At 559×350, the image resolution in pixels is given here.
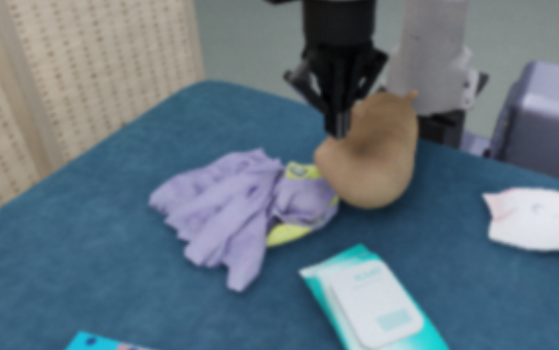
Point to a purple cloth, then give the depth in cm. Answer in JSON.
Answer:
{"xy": [208, 198], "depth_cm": 72.8}

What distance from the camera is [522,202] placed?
0.688m

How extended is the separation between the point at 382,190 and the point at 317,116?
0.301 metres

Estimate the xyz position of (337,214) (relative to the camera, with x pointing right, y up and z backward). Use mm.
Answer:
(84, -55, -743)

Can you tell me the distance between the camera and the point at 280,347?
588 mm

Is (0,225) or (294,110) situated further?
(294,110)

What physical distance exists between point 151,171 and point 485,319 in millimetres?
534

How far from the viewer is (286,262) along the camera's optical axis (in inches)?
26.78

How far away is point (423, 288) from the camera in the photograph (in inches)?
24.89

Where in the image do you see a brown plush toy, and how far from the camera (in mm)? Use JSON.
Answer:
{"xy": [378, 143], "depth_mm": 673}

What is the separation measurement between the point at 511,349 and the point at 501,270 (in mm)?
111

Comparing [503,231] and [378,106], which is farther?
[378,106]

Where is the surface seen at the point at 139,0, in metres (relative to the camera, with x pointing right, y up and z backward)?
(-0.347, 0.441, -1.339)

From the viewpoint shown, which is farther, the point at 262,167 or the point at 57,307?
the point at 262,167

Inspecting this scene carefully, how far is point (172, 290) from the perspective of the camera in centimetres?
66.1

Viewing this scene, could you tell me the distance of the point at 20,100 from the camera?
3.972 feet

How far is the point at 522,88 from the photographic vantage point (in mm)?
934

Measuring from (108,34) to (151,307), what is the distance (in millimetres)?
875

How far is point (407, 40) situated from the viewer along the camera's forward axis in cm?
87.1
